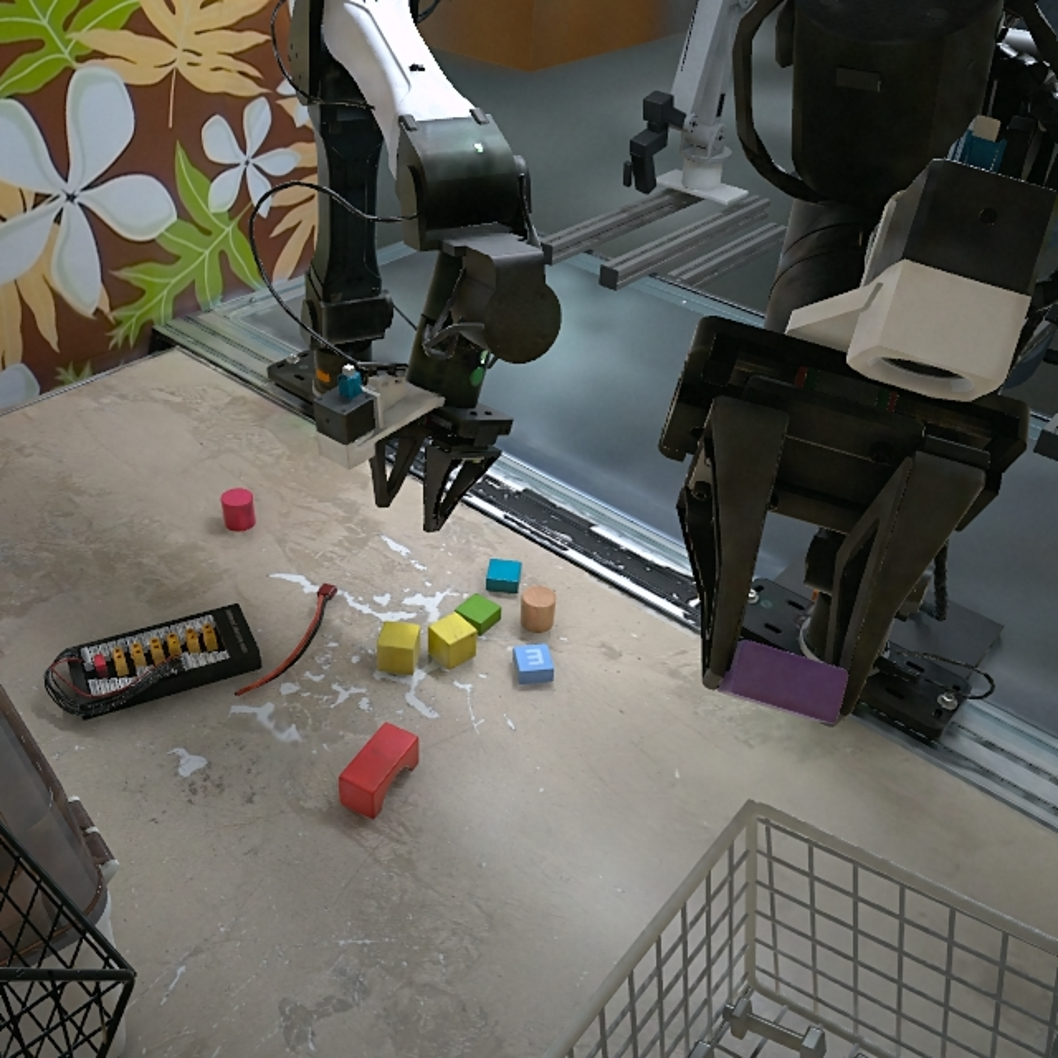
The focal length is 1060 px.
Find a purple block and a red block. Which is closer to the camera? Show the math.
Purple block: at (766, 681), depth ≈ 28.7 cm
Red block: at (371, 764), depth ≈ 74.0 cm
Depths: 28.7 < 74.0
Closer: purple block
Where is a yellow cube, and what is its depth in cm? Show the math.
Location: (455, 643)
Opposite edges: (441, 620), (464, 662)
Size in the image = √((464 − 441)² + (662 − 620)²) = 48 px
Actual size ≈ 4.0 cm
Depth = focal length × actual size / size in the image = 1060 × 4.0 / 48 = 88.3 cm
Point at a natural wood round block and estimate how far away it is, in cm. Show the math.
Location: (531, 620)
Opposite edges: (536, 632), (539, 585)
Size in the image = √((539 − 536)² + (632 − 585)²) = 47 px
Actual size ≈ 4.0 cm
Depth = focal length × actual size / size in the image = 1060 × 4.0 / 47 = 90.2 cm
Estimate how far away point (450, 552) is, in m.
0.984
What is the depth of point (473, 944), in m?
0.667
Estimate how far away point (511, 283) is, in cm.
67.4
